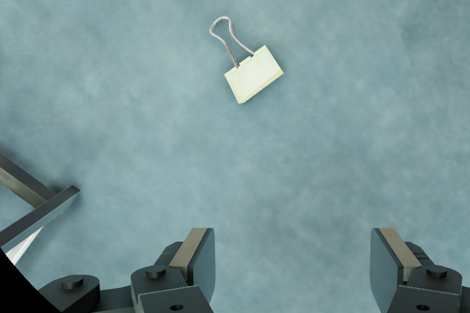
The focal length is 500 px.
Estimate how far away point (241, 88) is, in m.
0.319
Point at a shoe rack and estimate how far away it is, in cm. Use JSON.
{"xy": [9, 238], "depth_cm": 25.1}
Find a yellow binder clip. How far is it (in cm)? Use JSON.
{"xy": [246, 77], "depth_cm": 32.0}
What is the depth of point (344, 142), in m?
0.336
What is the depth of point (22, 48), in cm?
32.4
